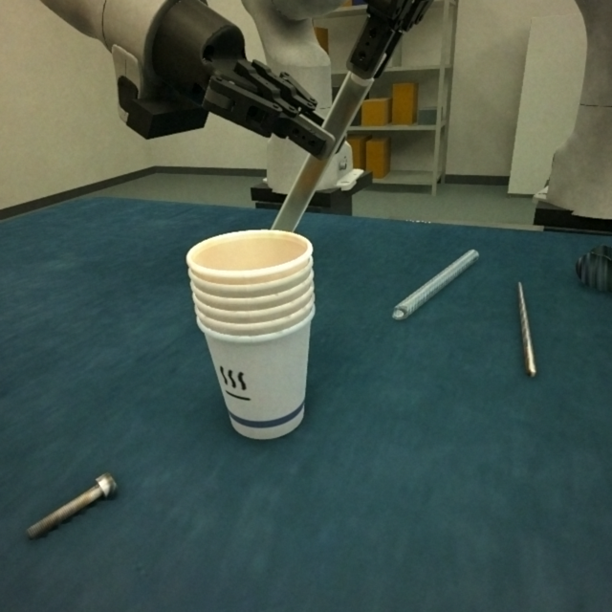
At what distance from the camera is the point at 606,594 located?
0.215 metres

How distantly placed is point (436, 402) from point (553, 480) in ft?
0.294

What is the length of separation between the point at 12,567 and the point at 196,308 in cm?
16.2

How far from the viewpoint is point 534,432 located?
31.1 centimetres

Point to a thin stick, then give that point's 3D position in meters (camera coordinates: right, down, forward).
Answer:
(533, 371), at (0.172, 0.050, 0.361)

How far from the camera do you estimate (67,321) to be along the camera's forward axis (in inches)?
19.28

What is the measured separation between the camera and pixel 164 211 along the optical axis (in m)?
0.874

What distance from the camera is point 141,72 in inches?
16.53

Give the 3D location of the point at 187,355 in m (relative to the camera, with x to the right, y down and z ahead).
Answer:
(-0.104, 0.043, 0.419)

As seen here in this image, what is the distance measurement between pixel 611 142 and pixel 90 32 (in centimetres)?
62.3

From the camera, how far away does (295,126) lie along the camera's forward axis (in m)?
0.395

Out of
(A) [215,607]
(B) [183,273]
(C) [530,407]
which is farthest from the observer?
(B) [183,273]

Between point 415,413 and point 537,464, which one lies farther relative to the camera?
point 415,413

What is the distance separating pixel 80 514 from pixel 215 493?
0.075 m

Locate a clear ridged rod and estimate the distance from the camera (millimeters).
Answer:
(398, 310), 460 millimeters

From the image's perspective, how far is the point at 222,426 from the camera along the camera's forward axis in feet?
1.086

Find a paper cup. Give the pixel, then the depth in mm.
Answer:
(268, 255), 321 mm

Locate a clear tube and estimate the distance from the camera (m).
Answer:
(345, 117), 0.391 m

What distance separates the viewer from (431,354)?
400 mm

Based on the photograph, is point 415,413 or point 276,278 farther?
point 415,413

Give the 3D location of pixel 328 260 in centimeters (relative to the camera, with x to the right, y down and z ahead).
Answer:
(2.9, -5.8, 60.9)
